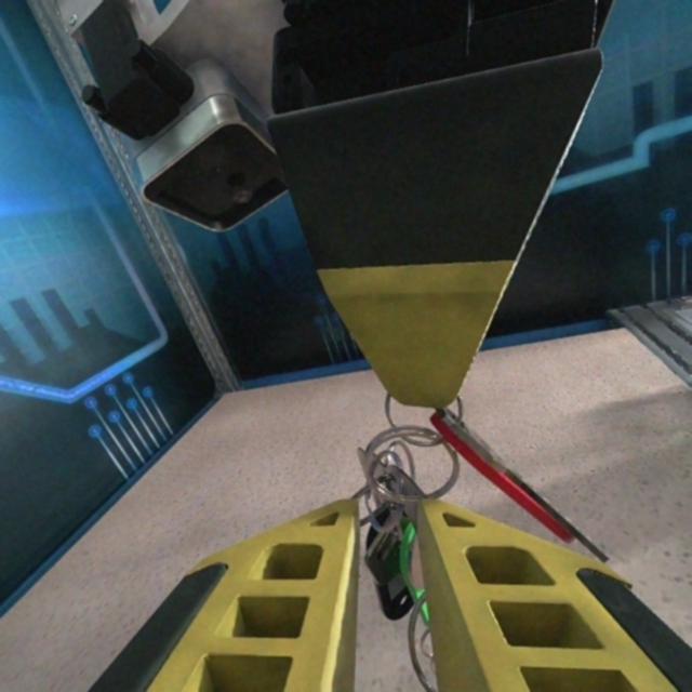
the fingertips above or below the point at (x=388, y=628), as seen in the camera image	above
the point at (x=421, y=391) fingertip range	3.2cm
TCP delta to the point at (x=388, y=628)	right 1.6cm, down 21.3cm and forward 9.9cm
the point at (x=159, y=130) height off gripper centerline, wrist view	up 8.9cm
